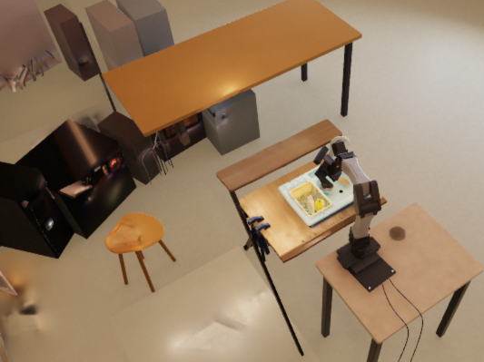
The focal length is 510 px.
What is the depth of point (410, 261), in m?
2.268
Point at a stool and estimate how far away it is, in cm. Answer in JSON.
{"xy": [145, 233], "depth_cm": 274.0}
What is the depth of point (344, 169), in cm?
208.1
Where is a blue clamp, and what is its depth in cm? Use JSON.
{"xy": [261, 242], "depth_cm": 241.1}
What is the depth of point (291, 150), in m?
2.555
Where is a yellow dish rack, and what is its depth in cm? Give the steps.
Position in the image: (293, 194)
Edge pixels: (299, 207), (319, 190)
Span in pixels = √((319 − 299)² + (207 − 190)²) = 26 px
Actual span ≈ 12.2 cm
Depth = focal length × actual span ÷ span in pixels = 510 × 12.2 ÷ 26 = 239.3 cm
